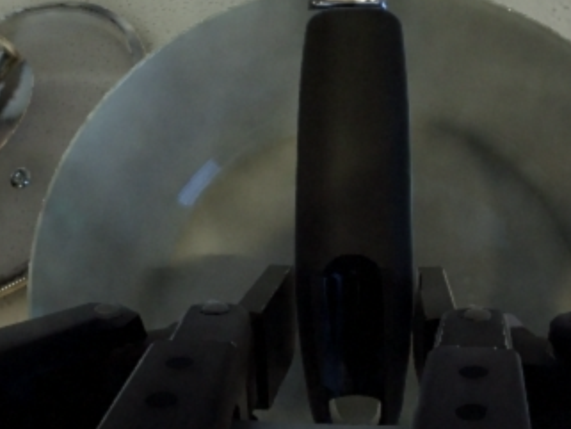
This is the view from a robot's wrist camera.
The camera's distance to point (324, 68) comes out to 0.120 meters.
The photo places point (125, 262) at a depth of 0.176 meters.
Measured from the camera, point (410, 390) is 0.161 meters away.
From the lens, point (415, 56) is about 0.179 meters away.
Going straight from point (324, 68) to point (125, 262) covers 0.099 meters.
